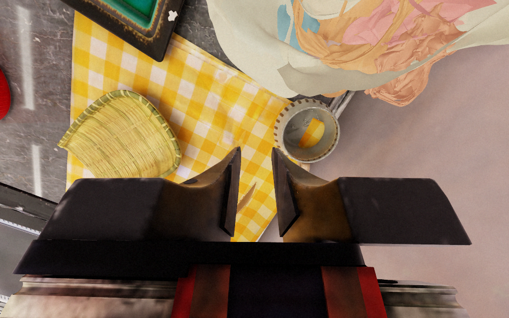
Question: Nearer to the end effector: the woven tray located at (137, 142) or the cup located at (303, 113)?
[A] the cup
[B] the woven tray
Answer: [A] the cup

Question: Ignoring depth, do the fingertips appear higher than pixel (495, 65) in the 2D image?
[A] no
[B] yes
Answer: [A] no

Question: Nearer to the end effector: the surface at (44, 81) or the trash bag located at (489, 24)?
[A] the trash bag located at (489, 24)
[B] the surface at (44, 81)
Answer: [A] the trash bag located at (489, 24)

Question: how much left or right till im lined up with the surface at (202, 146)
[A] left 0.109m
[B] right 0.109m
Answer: [A] left 0.109m

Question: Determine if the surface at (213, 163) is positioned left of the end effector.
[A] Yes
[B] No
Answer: [A] Yes

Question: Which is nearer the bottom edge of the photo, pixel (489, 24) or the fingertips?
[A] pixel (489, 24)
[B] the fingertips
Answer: [B] the fingertips

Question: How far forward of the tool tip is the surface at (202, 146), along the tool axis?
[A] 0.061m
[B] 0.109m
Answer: [B] 0.109m

